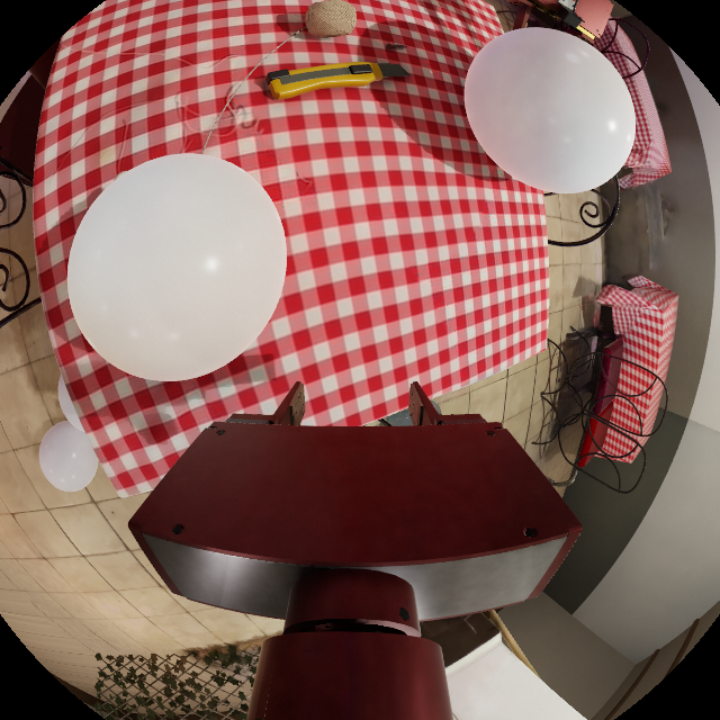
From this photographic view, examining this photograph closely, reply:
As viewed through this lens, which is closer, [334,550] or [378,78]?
[334,550]

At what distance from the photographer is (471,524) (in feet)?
0.247

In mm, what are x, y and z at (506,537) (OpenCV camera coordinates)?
(41, 50, 69)

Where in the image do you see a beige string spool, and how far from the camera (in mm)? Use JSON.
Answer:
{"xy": [331, 21], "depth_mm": 164}

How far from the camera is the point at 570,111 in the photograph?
0.156m

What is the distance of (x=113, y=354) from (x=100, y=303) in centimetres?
3.1

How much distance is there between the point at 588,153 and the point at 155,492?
389 mm

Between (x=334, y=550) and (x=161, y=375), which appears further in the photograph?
(x=161, y=375)

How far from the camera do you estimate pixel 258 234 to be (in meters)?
0.135

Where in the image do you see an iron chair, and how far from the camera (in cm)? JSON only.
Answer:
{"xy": [19, 306], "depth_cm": 26.4}

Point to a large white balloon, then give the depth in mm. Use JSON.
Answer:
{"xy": [514, 100], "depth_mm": 180}

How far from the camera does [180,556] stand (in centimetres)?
6.7

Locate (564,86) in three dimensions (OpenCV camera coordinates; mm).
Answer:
(177, -237, 141)

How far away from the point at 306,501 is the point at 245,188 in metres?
0.144

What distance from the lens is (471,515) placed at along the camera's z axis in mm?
79

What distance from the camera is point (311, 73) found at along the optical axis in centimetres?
20.1

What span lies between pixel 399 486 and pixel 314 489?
0.093 ft

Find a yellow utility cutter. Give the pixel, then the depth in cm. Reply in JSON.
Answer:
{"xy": [299, 80], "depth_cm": 20.0}

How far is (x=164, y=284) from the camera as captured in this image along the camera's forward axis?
0.349 ft

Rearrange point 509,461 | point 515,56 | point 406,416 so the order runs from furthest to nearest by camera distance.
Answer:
1. point 406,416
2. point 515,56
3. point 509,461

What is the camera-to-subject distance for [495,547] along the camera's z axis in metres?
0.066
